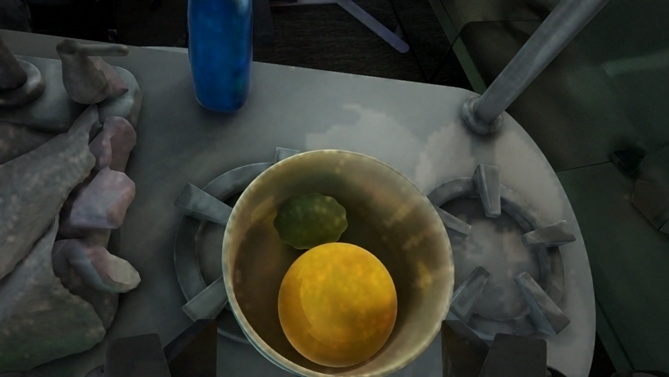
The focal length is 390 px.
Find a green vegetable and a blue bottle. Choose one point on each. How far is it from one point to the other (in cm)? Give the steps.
Green vegetable: at (316, 212), depth ≈ 22.8 cm
Blue bottle: at (227, 43), depth ≈ 26.1 cm
Gap in the image plane ≈ 12.6 cm
Depth gap = 26.1 - 22.8 = 3.3 cm
Distance = √(gap in the image plane² + depth gap²) = √(12.6² + 3.3²) = 13.0 cm
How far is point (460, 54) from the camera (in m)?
1.787
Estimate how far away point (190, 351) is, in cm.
10.1
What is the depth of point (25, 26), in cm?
150.4
